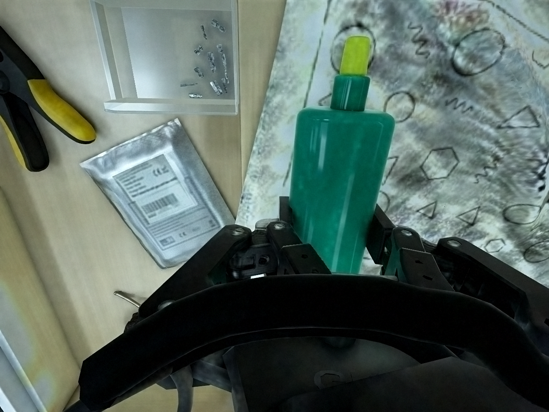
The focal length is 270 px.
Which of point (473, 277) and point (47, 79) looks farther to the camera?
point (47, 79)

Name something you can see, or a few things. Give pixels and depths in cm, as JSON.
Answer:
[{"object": "silver packet", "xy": [168, 218], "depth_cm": 36.9}, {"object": "green bottle", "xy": [321, 170], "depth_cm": 12.6}]

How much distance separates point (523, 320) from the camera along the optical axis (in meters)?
0.083

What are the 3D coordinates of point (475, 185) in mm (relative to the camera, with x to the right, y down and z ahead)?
(155, -16, 209)

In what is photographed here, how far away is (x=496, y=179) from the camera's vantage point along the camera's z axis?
205 millimetres

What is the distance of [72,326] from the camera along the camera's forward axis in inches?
18.46

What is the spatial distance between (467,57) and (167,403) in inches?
25.15

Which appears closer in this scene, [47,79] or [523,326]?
[523,326]

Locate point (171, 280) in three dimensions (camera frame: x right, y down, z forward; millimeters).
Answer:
(-33, 24, 86)

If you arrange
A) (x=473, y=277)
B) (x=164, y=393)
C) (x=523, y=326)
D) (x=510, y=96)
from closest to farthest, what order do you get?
(x=523, y=326) → (x=473, y=277) → (x=510, y=96) → (x=164, y=393)

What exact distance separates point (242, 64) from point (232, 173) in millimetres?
194

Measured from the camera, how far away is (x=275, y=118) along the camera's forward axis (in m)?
0.184

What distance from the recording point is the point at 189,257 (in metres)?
0.403

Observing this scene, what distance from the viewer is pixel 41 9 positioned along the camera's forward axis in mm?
275

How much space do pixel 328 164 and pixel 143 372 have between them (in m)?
0.111

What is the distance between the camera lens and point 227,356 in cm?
6.9

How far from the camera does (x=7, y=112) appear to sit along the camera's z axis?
290 mm

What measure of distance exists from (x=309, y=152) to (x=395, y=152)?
0.335 feet
